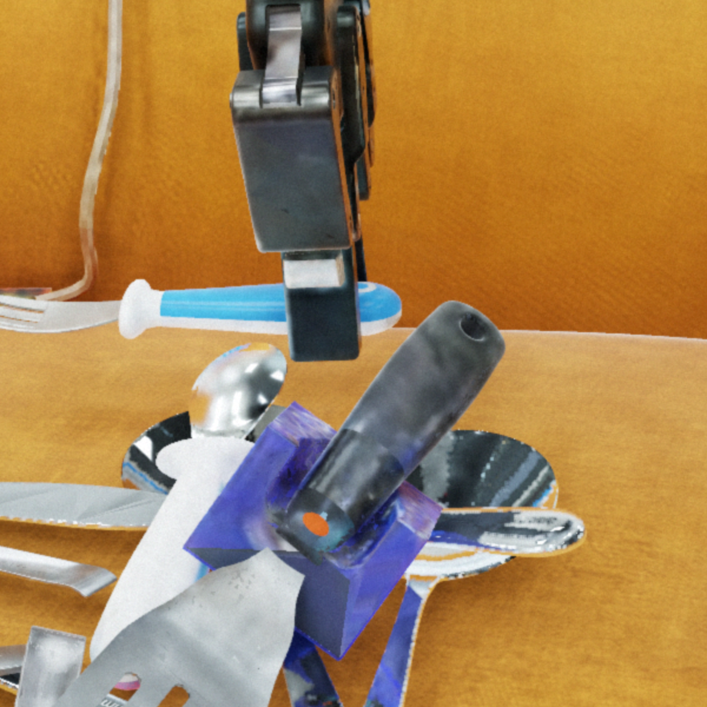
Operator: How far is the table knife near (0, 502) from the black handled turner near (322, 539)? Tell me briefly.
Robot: From the table knife near (0, 502) to the black handled turner near (322, 539) it is 13.4 centimeters.
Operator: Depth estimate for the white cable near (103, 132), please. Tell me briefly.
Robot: The white cable near (103, 132) lies at roughly 78.1 centimeters from the camera.
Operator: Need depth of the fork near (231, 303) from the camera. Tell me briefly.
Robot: The fork near (231, 303) appears at a camera distance of 66.3 centimeters.
